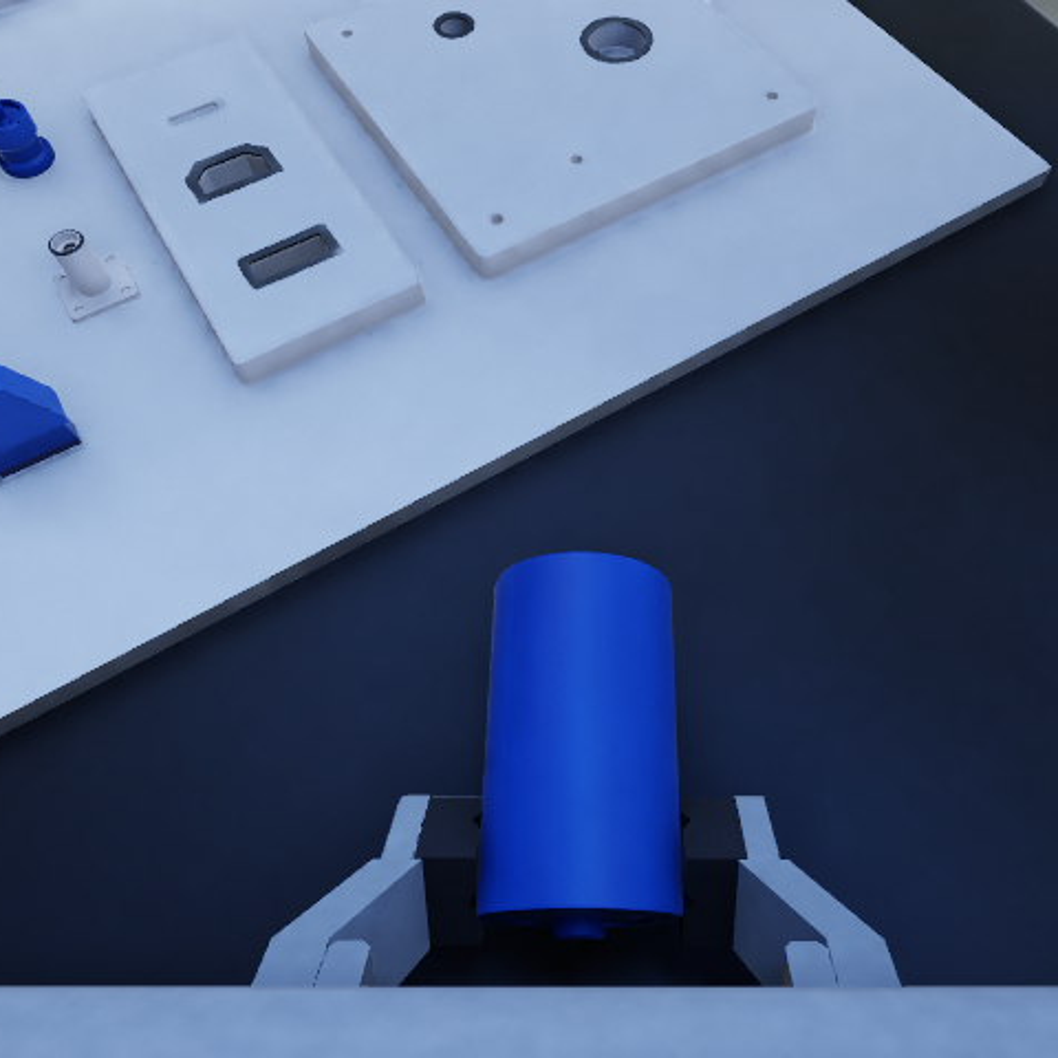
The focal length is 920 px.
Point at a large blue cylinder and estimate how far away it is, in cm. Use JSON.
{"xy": [558, 796], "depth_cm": 14.0}
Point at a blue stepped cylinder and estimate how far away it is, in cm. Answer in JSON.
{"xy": [20, 142], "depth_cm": 25.0}
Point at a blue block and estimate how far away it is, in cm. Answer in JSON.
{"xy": [34, 419], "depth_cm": 20.3}
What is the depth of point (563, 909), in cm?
13.3
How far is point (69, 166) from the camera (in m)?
0.261
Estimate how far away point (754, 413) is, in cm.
23.0
